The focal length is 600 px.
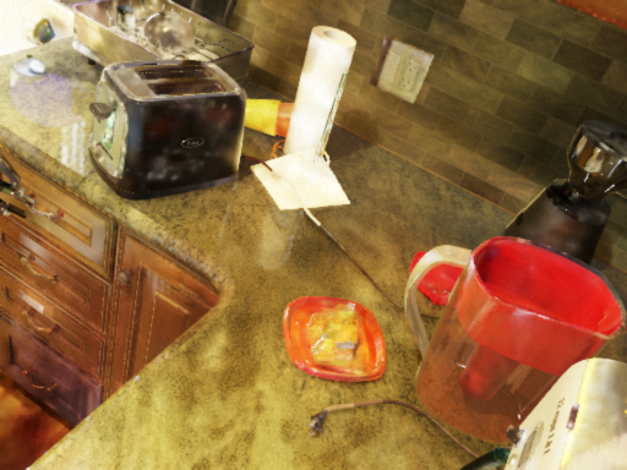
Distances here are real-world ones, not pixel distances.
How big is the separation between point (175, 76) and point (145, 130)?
169mm

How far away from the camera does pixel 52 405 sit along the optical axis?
5.023 feet

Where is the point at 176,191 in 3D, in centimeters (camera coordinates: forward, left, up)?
(106.7, 24.5, 7.8)

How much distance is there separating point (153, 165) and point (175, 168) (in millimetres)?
43

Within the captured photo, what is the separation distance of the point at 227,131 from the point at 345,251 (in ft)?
0.983

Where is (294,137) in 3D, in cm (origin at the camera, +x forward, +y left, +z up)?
(122.5, 3.9, 20.0)

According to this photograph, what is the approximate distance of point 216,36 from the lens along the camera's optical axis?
4.661 feet

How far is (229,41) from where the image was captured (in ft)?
4.536

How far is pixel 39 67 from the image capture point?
126.3 cm

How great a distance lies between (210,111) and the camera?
1.004 meters

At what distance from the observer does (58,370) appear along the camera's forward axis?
56.26 inches

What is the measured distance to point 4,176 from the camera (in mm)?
1191

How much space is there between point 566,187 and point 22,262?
1.106 m

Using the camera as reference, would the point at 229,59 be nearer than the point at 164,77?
No

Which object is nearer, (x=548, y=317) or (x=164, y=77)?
(x=548, y=317)

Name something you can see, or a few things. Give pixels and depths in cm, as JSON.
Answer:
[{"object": "red pitcher", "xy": [505, 287], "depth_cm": 83.6}]

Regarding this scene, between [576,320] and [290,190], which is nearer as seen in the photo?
[576,320]

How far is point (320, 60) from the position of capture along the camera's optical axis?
1.102 meters
